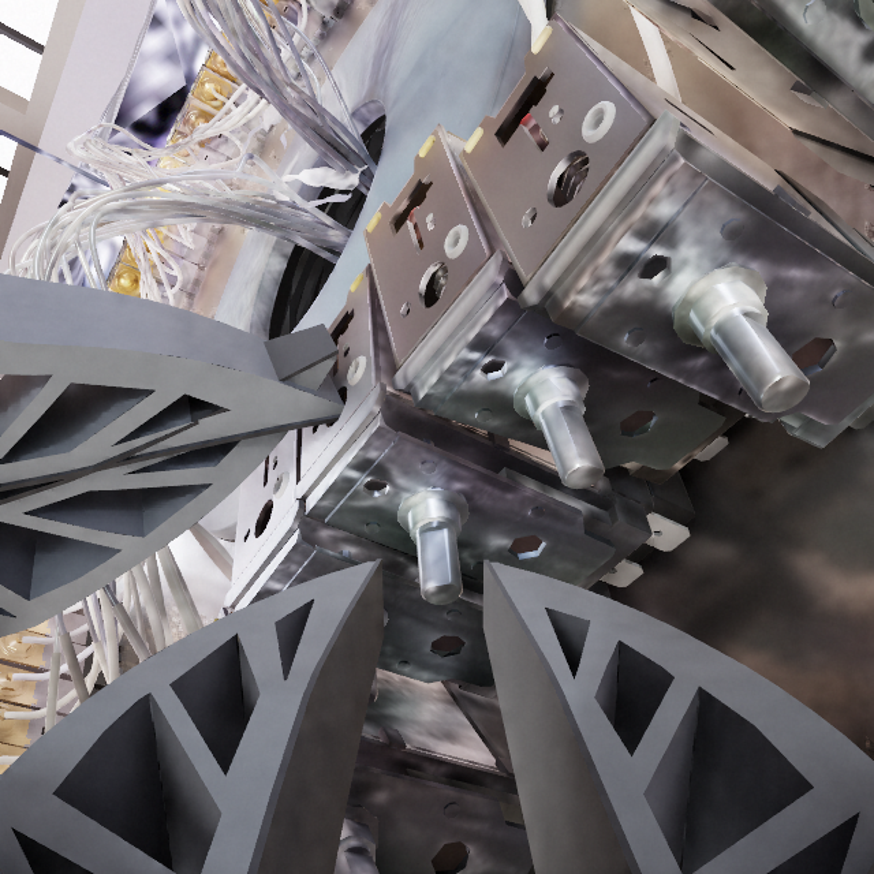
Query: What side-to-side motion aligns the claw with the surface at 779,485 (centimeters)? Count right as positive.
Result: 5.7
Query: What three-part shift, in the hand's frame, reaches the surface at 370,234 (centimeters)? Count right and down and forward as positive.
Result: -0.9, -4.9, 3.8
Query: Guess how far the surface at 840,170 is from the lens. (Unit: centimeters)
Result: 13.9
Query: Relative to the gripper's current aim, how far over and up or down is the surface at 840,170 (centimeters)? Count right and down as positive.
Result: 6.5, -5.9
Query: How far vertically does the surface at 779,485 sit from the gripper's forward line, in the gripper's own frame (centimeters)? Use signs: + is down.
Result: -1.0
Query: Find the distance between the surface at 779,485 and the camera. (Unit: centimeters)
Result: 14.4
